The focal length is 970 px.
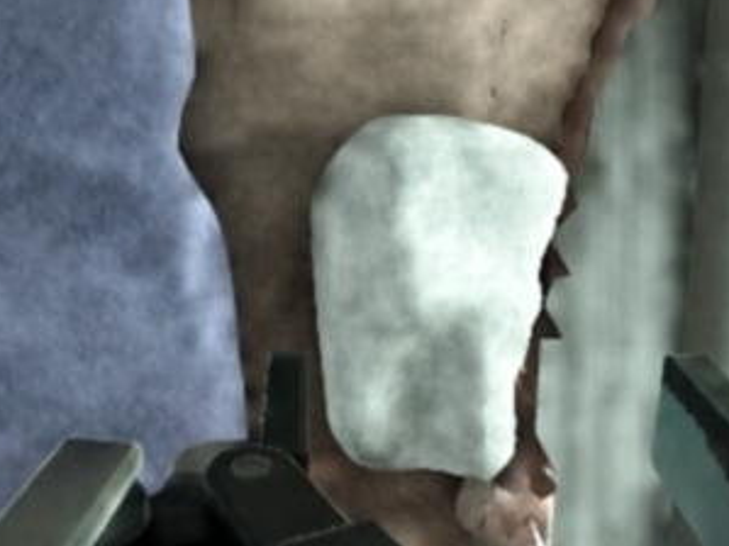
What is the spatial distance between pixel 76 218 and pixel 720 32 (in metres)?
0.158

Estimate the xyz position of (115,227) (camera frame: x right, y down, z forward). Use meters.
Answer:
(-0.050, -0.009, 0.194)

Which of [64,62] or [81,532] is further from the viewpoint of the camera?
[64,62]

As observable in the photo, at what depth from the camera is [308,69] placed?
22.0 cm

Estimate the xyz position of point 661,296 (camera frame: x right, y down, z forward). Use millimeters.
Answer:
(82, 6, 275)

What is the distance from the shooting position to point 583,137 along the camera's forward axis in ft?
0.700

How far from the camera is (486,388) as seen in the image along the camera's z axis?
0.694 ft

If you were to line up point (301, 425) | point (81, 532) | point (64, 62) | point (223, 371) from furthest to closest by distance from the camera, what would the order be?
point (223, 371)
point (64, 62)
point (301, 425)
point (81, 532)

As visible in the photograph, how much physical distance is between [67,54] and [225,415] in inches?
3.23

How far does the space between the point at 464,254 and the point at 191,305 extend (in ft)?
0.189

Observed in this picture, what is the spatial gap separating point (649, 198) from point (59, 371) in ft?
0.524

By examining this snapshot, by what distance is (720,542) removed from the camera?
14.4 centimetres

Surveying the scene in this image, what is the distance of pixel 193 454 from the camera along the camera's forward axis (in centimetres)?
13.4

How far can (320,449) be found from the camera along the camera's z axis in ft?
0.815

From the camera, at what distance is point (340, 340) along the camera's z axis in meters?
0.210

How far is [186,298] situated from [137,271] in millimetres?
11

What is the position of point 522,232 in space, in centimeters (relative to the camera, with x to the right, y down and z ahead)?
(3.3, -0.8, 20.3)

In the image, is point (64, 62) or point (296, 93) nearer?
point (64, 62)

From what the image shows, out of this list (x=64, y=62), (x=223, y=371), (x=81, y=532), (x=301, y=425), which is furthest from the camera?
(x=223, y=371)

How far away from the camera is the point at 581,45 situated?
221 millimetres

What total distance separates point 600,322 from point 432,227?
96mm

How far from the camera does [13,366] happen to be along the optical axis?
202 millimetres

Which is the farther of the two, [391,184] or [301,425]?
[391,184]
